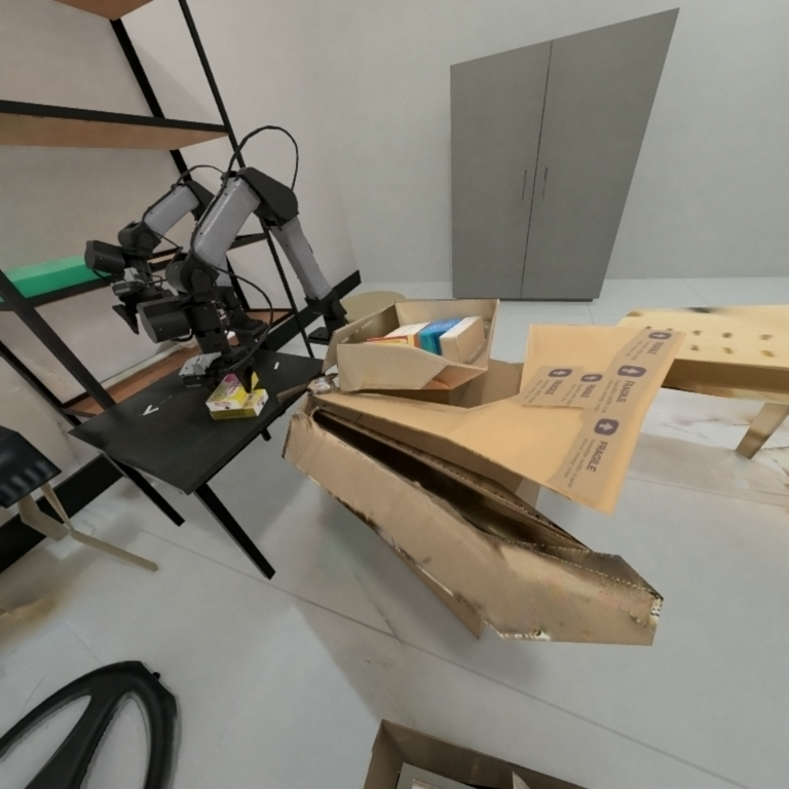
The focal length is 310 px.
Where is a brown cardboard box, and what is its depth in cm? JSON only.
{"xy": [470, 537], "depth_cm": 34.7}
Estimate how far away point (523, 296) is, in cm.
201.0
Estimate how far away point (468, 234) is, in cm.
190.2
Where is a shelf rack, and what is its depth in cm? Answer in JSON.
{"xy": [87, 125], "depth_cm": 82.1}
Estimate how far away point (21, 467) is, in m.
0.59
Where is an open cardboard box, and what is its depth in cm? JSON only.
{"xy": [427, 373], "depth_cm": 49.6}
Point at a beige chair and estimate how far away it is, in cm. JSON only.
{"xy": [49, 526], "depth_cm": 98.1}
